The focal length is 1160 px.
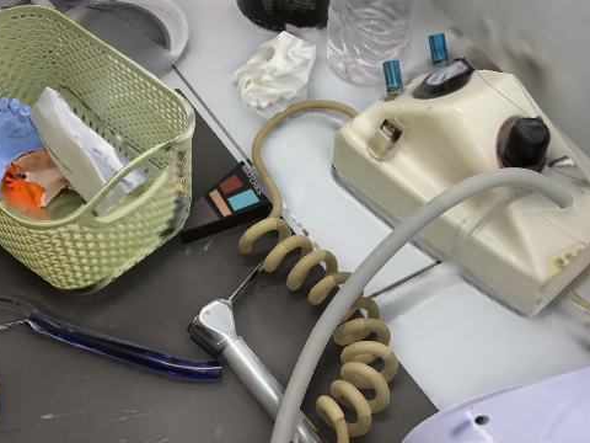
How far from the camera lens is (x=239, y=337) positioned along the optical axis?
665 mm

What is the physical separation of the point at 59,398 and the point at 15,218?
4.29 inches

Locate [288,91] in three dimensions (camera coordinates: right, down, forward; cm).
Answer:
(-0.5, -8.8, 78.5)

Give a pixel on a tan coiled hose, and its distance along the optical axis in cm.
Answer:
(357, 351), 64.6 cm

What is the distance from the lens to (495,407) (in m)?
0.590

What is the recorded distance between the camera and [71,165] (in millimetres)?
715

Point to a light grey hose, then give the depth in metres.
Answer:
[317,345], 0.641 metres

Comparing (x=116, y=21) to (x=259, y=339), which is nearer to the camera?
(x=259, y=339)

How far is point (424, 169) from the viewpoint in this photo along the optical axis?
0.708 m

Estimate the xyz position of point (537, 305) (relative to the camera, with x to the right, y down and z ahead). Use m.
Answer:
(0.144, 0.050, 0.690)

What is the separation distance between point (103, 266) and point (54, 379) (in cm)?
7.1

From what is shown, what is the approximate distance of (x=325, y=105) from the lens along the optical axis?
2.581ft

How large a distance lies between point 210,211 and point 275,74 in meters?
0.116

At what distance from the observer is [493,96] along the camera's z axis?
2.291 feet

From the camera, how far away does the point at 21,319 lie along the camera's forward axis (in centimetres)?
68.6

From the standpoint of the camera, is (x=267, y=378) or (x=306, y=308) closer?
(x=267, y=378)

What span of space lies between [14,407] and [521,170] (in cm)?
31.7

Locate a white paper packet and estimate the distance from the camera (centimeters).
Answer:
(62, 144), 71.7 centimeters

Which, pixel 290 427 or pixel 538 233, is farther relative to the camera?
pixel 538 233

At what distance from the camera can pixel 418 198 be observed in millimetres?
711
